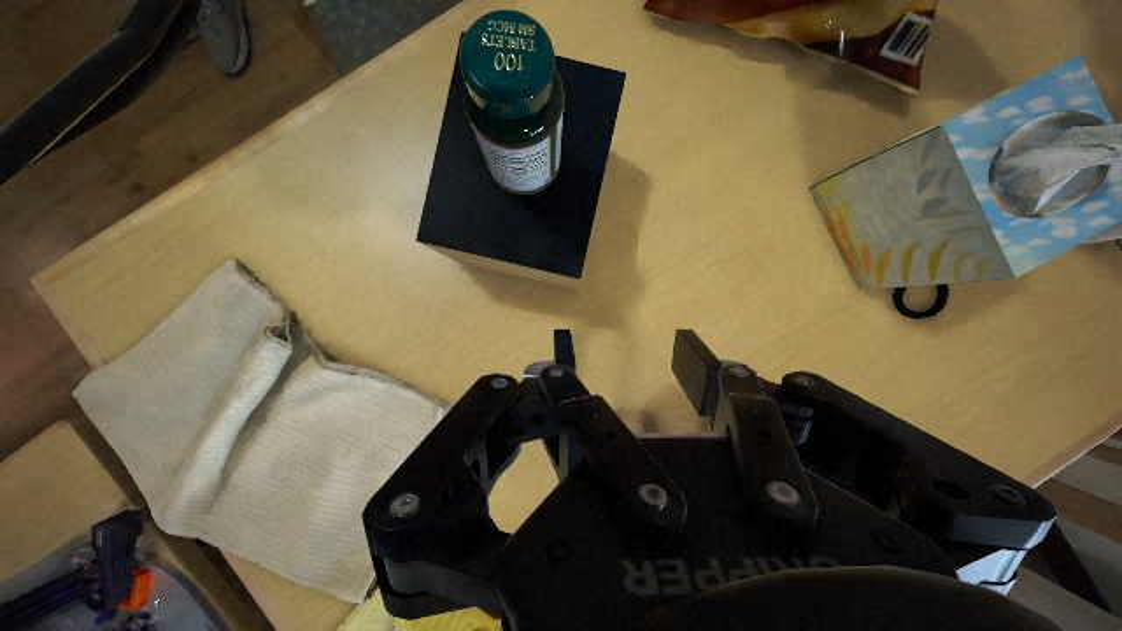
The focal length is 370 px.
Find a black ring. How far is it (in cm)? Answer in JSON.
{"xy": [942, 291], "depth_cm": 37.8}
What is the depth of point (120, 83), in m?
0.080
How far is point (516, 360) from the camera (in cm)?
37.2
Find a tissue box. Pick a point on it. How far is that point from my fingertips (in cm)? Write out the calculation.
Where the fingertips would meet: pixel (621, 346), depth ≈ 17.2 cm
Tissue box: pixel (1000, 183), depth ≈ 25.6 cm
Forward = object depth - fingertip depth = 25.6 - 17.2 = 8.4 cm
Right of the fingertips ≈ 27.8 cm
Down from the fingertips ≈ -10.6 cm
Total distance = √(forward² + right² + down²) = √(8.4² + 27.8² + (-10.6)²) = 30.9 cm
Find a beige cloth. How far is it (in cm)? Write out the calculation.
Location: (214, 397)
Edge pixels: (189, 537), (320, 350)
Size in the image = √((320 - 189)² + (537 - 350)²) = 228 px
Physical size ≈ 21.7 cm
Depth = focal length · physical size / size in the image = 370 · 21.7 / 228 = 35.2 cm
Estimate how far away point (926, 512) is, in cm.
7.7
